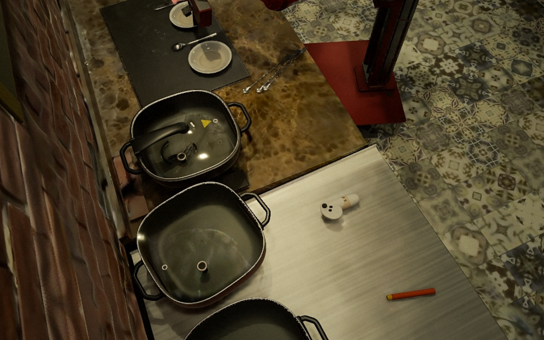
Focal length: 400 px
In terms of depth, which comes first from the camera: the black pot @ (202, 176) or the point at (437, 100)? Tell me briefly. It looks like the black pot @ (202, 176) is nearer.
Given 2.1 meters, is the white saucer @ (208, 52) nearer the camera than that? Yes
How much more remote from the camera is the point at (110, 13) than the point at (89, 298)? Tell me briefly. It's 0.88 meters deeper.
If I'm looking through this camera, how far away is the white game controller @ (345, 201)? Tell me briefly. 1.21 meters, roughly.
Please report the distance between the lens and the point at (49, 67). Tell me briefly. About 1.08 meters from the camera.
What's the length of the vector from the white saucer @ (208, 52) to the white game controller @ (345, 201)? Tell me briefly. I'd say 0.77 meters.
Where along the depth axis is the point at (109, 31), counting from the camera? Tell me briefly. Close to 1.58 meters.
